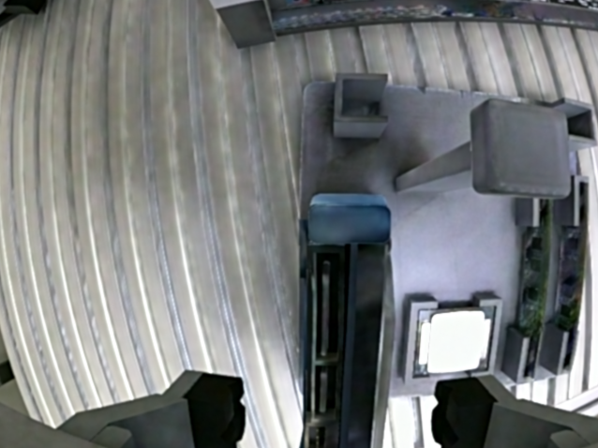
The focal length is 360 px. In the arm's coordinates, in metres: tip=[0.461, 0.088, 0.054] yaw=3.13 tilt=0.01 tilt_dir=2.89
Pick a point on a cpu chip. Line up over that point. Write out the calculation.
Cpu chip: pixel (458, 348)
Spot straight below the gripper: (338, 391)
Offset right in the image ≈ 0.083 m
Offset up in the image ≈ -0.038 m, after correcting for the viewing angle (in raw pixels, the point is above the landing spot)
Image right, in the arm's axes = (cos(yaw), sin(yaw)) = (cos(3.13), sin(3.13)) = (-1.000, 0.012)
Image up, in the arm's axes = (-sin(yaw), cos(yaw)) = (-0.012, -1.000)
Move = offset right × image right + offset up × image up = 0.083 × (-1.000, 0.012) + (-0.038) × (-0.012, -1.000) = (-0.083, 0.039) m
Goal = tip + move = (0.461, 0.088) + (-0.083, 0.039) = (0.378, 0.127) m
Distance to move = √((-0.083)² + 0.039²) = 0.092 m
Lined up before the move (within 0.02 m)? 0.092 ≥ 0.02, so no
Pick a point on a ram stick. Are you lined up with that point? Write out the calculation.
Ram stick: pixel (571, 275)
Spot straight below the gripper: (338, 391)
Offset right in the image ≈ 0.168 m
Offset up in the image ≈ 0.008 m
Image right, in the arm's axes = (cos(yaw), sin(yaw)) = (cos(3.13), sin(3.13)) = (-1.000, 0.012)
Image up, in the arm's axes = (-sin(yaw), cos(yaw)) = (-0.012, -1.000)
Move = offset right × image right + offset up × image up = 0.168 × (-1.000, 0.012) + 0.008 × (-0.012, -1.000) = (-0.168, -0.006) m
Goal = tip + move = (0.461, 0.088) + (-0.168, -0.006) = (0.293, 0.082) m
Distance to move = √((-0.168)² + (-0.006)²) = 0.168 m
Lined up (within 0.02 m)? 0.168 ≥ 0.02, so no
